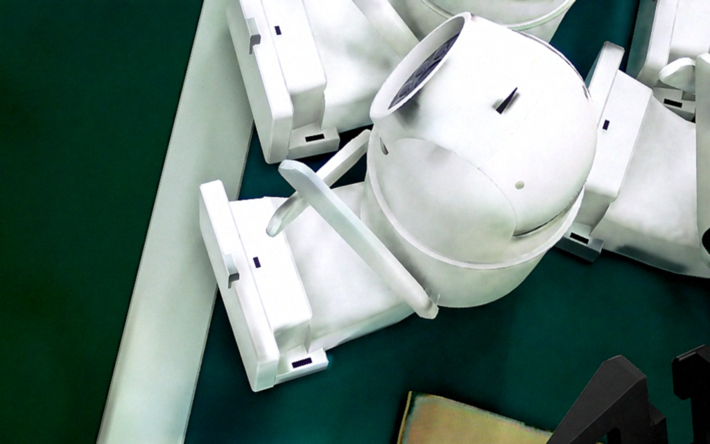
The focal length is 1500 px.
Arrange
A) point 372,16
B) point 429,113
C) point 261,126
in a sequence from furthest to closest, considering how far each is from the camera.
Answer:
point 261,126 → point 372,16 → point 429,113

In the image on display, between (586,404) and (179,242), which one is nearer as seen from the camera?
(586,404)

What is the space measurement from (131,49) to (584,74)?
248 mm

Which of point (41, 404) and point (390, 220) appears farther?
point (41, 404)

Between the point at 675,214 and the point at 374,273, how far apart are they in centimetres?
15.5

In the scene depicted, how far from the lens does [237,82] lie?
801 millimetres

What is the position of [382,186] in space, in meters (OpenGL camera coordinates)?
(0.012, 0.015, -0.659)

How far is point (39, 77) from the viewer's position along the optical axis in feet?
2.648

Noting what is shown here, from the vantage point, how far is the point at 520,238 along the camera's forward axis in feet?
2.088

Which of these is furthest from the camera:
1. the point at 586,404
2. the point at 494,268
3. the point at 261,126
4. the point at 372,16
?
the point at 261,126

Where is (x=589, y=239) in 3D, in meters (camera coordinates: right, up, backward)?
(0.120, -0.009, -0.767)

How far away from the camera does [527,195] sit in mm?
607

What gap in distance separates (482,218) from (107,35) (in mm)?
295

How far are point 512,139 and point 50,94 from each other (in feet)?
1.018

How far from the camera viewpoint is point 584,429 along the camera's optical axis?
1.752 ft

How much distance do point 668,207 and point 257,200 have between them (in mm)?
205

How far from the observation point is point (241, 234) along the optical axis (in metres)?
0.707

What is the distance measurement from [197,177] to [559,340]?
0.206m

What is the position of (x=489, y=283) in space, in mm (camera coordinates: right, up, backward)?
(62, -28, -683)

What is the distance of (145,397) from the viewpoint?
0.740m

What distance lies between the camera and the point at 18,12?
2.687 feet

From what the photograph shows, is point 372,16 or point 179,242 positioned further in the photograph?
point 179,242

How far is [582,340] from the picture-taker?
76.9 centimetres
